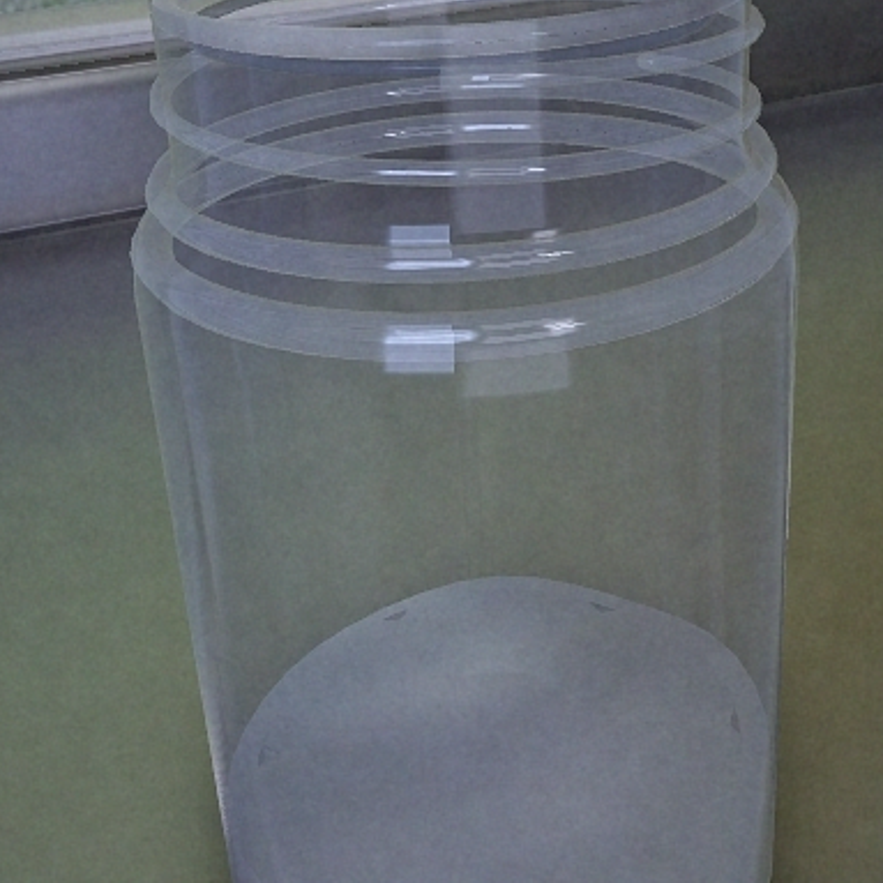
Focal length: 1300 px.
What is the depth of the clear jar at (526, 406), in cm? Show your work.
Real size ≈ 4.8 cm
Edges: (152, 406), (792, 406)
Apparent size = 792 - 152 = 640 px
Distance = focal length · real size / apparent size = 1300 · 4.8 / 640 = 9.8 cm
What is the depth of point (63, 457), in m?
0.22
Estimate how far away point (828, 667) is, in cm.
16.1
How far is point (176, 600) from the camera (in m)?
0.18
